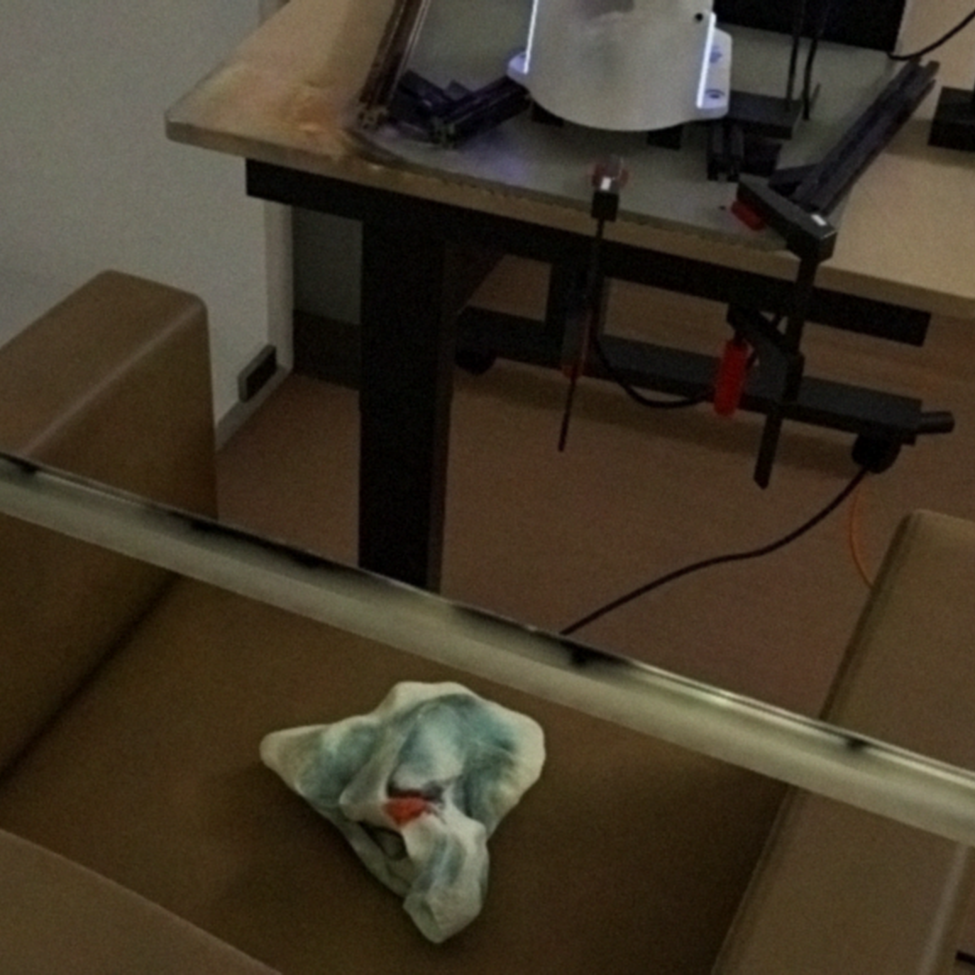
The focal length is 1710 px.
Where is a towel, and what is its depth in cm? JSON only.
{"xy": [420, 820], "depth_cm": 112.6}
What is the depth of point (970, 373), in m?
2.498
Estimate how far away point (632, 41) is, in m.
1.337
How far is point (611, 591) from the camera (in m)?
2.120
